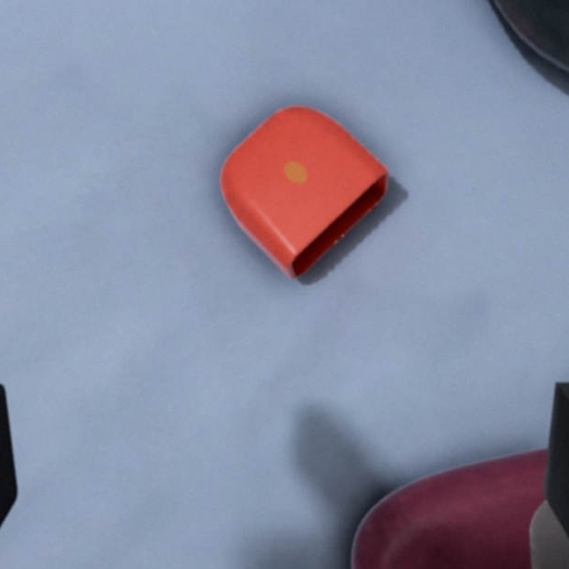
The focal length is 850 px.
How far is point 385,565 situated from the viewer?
6.45 inches

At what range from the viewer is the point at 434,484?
17.0 centimetres

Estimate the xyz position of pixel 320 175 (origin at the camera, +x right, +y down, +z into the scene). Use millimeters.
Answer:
(7, -21, 166)

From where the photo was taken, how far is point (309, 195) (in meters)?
0.17

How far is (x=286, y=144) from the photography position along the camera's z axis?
0.17 m

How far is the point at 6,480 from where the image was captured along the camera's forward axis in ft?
0.26

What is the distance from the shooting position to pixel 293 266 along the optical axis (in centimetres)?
17.8

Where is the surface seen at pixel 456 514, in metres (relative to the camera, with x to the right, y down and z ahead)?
(0.034, 0.046, 0.165)

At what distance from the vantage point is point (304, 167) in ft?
0.55

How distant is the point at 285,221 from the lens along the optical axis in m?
0.17
